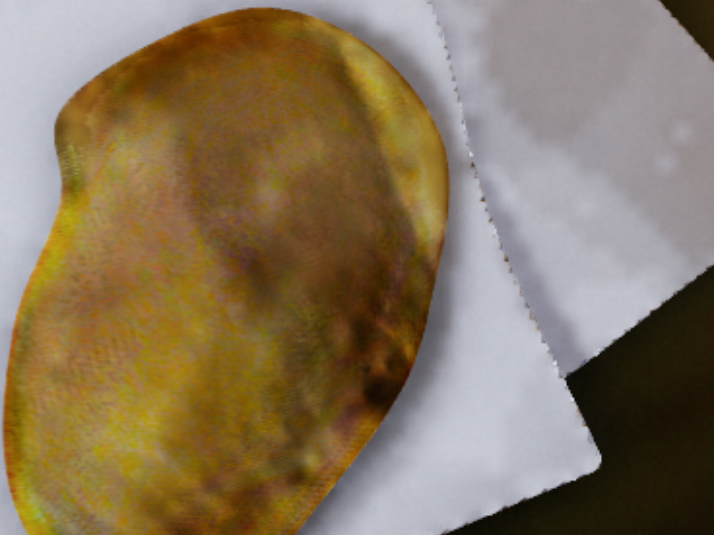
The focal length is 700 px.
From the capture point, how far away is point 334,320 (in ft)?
0.354

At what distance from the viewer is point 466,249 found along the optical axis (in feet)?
0.372

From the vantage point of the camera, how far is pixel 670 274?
10.6 centimetres

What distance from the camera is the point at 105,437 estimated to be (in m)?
0.115

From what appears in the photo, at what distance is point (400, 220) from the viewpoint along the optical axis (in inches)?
4.43

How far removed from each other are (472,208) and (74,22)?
0.088m

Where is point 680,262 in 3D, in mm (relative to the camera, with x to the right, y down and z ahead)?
(52, -1, 106)

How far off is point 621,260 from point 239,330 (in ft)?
0.198

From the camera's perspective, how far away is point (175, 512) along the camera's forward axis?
11.3cm

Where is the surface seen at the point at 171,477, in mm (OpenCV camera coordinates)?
(-26, 31, 112)

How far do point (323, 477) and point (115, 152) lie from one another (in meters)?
0.063

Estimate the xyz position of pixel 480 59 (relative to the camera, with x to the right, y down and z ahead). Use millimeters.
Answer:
(22, -36, 117)

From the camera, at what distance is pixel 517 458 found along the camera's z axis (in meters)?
0.109

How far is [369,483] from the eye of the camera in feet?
0.382

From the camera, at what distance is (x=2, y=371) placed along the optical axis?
14.0 centimetres

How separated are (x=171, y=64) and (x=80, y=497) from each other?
7.0 cm
